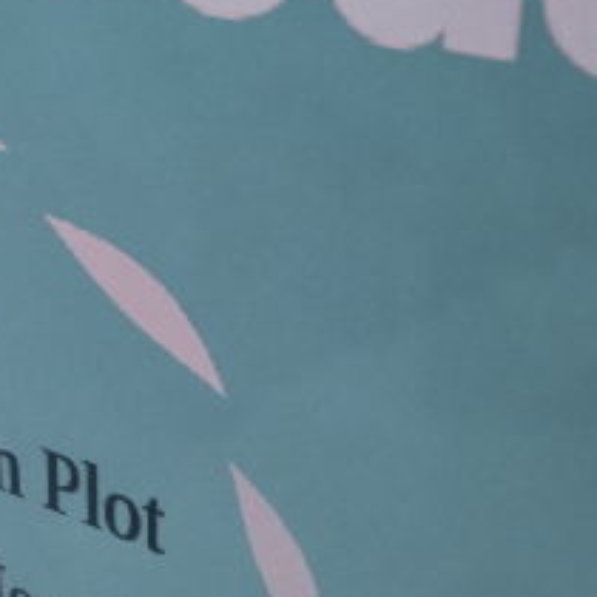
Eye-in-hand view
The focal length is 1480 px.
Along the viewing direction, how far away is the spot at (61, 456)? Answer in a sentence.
The range from the camera to the spot at (61, 456) is 143 mm.
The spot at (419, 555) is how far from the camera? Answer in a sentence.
The spot at (419, 555) is at a depth of 125 mm.
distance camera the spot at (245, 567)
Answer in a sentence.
The spot at (245, 567) sits 136 mm from the camera.
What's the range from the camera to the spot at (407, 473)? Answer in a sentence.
The spot at (407, 473) has a depth from the camera of 123 mm.
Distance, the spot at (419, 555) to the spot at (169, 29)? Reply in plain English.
Straight-line distance, the spot at (419, 555) to the spot at (169, 29): 48 mm.
